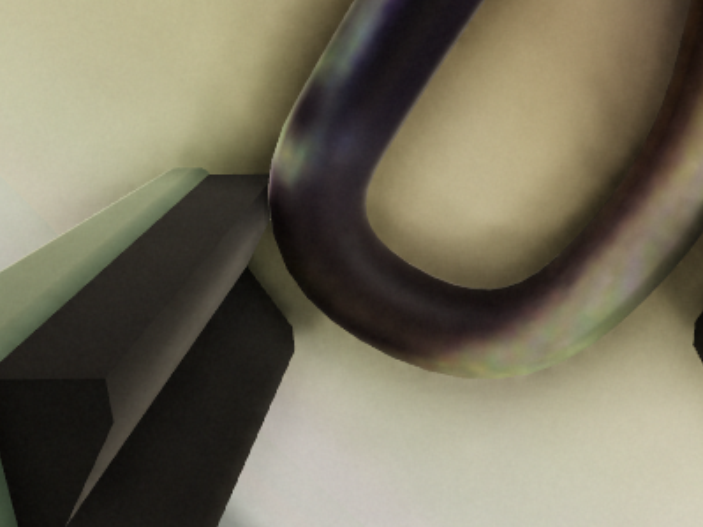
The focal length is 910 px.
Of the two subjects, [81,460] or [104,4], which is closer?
[81,460]

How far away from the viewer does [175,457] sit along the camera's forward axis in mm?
73

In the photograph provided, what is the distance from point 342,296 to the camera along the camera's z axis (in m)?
0.10

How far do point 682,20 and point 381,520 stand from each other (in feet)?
0.23

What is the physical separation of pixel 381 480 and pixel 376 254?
0.117 ft

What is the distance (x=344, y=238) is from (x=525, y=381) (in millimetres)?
31

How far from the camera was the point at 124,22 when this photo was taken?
0.10 meters

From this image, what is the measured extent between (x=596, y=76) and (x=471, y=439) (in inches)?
1.85

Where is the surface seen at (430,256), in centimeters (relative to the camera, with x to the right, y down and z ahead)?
(0.9, -0.1, 10.4)

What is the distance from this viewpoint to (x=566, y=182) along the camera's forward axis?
0.10m

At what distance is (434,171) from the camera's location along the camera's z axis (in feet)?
0.33

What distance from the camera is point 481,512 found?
0.12m

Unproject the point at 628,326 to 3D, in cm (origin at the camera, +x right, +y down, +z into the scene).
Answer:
(3.3, 0.7, 10.4)

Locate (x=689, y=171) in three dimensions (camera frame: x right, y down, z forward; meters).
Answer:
(0.033, -0.009, 0.085)

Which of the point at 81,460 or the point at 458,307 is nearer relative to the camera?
the point at 81,460

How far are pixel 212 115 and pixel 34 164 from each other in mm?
21

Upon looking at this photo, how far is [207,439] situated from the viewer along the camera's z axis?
0.258 feet

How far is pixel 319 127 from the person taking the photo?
0.291ft

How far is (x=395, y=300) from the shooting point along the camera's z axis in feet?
0.31

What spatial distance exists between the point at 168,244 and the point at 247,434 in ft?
0.07

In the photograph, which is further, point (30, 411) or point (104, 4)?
point (104, 4)
